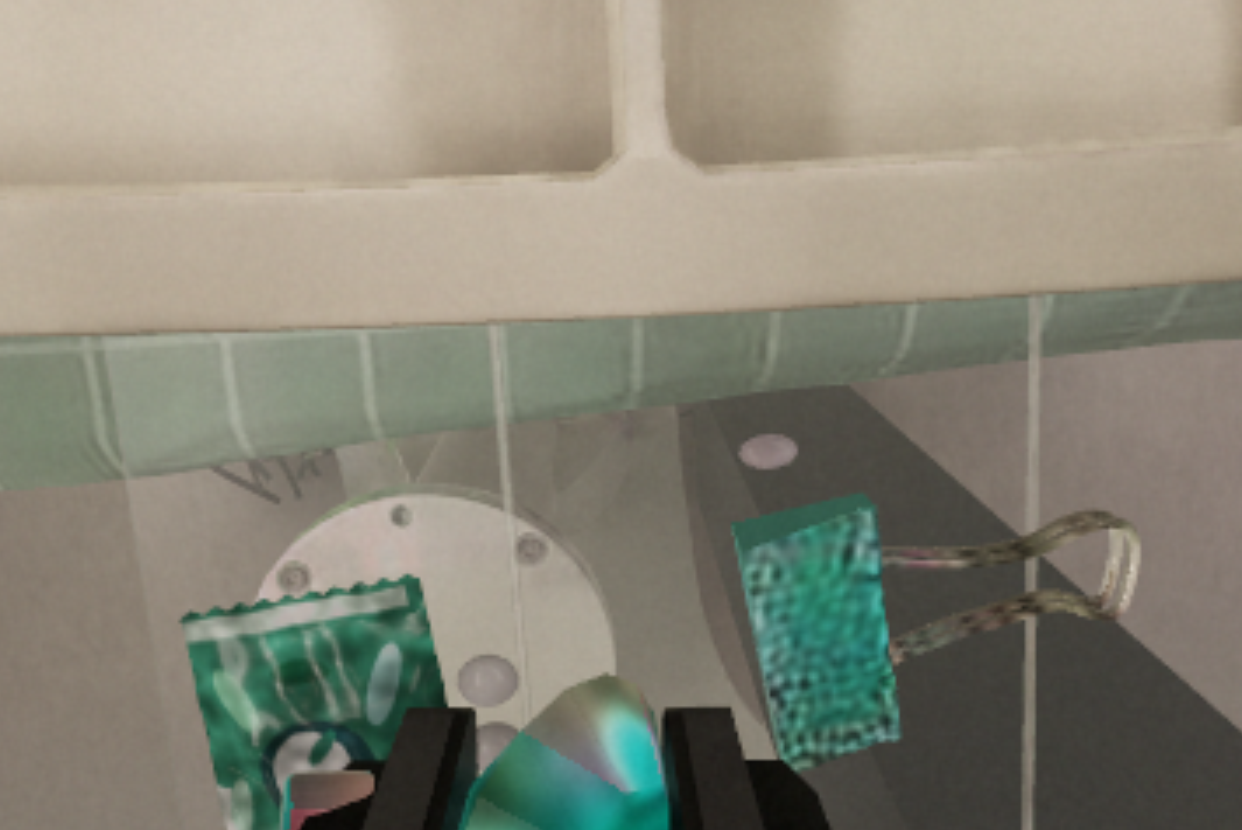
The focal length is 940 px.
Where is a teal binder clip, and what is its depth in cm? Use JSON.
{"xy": [841, 684], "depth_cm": 13.3}
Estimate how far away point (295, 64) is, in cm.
6.7
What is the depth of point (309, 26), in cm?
6.7
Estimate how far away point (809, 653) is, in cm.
13.1
